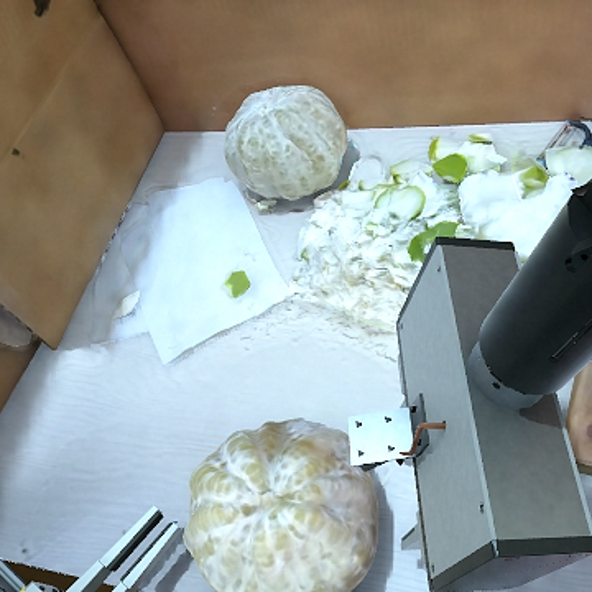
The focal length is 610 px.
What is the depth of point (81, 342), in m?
0.576
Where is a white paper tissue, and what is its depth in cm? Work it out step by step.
Pixel: (217, 232)
Endpoints: (136, 291), (257, 229)
Apparent size = sqrt((257 - 136)^2 + (291 - 229)^2) = 136 px
Real size ≈ 13.2 cm
Depth = focal length * real size / apparent size = 610 * 13.2 / 136 = 59.2 cm
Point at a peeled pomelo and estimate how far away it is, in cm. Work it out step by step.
Pixel: (291, 122)
Endpoints: (223, 143), (346, 143)
Apparent size = 346 - 223 = 123 px
Real size ≈ 12.0 cm
Depth = focal length * real size / apparent size = 610 * 12.0 / 123 = 59.5 cm
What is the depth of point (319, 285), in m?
0.547
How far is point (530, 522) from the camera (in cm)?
23.5
